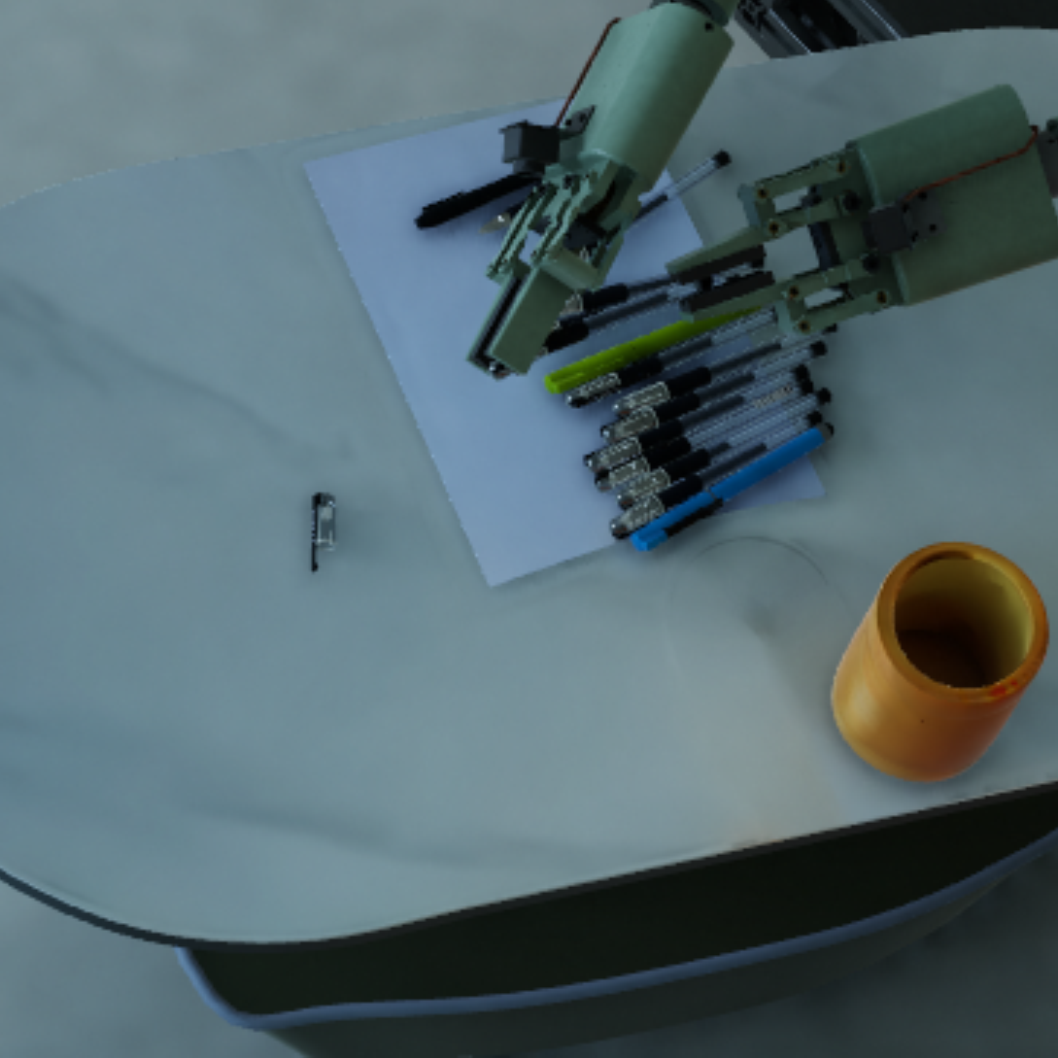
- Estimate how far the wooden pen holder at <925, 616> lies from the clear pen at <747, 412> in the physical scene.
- 0.5ft.
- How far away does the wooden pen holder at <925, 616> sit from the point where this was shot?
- 7.2ft.
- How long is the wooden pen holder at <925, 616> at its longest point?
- 0.5ft.
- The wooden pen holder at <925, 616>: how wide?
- 0.3ft.
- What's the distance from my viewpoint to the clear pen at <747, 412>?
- 7.5ft.
